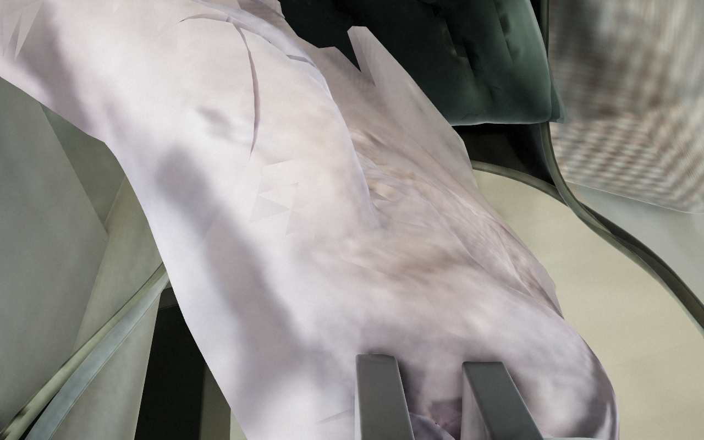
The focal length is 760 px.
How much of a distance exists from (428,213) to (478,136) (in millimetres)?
492

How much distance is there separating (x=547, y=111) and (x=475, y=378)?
0.453 meters

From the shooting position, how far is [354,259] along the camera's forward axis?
0.446ft

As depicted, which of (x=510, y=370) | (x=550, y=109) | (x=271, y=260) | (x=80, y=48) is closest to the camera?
(x=510, y=370)

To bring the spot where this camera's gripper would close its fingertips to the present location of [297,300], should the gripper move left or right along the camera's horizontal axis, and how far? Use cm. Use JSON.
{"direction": "left", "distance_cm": 2.2}

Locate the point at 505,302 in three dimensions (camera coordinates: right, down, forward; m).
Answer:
(0.026, 0.014, 0.131)

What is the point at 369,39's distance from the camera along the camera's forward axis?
38.2 centimetres

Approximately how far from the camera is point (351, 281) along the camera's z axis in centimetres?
13.2

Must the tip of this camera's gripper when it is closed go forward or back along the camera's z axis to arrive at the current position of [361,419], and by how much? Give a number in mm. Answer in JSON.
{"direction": "back", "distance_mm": 27}

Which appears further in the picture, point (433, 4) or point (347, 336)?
point (433, 4)

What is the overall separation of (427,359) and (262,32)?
89 millimetres

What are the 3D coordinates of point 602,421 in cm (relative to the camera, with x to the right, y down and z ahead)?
(4.2, 3.4, 12.7)

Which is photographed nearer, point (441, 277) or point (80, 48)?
point (441, 277)

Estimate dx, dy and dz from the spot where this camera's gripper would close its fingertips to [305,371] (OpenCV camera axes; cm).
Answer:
(-2.1, -0.5, 1.1)

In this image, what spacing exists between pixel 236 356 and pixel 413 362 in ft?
0.133

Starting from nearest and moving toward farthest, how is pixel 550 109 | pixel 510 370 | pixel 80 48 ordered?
pixel 510 370 < pixel 80 48 < pixel 550 109

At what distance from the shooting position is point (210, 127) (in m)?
0.142

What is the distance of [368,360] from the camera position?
12.3 cm

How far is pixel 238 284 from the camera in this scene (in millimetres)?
145

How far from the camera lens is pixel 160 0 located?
0.166 meters

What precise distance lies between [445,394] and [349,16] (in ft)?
1.233

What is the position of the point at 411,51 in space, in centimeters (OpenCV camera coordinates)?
(3.7, -10.5, 47.6)

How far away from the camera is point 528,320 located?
129 millimetres

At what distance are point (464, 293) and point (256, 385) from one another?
0.045 meters

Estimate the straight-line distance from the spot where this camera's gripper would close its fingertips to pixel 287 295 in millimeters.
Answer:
33

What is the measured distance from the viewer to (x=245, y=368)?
0.481 ft
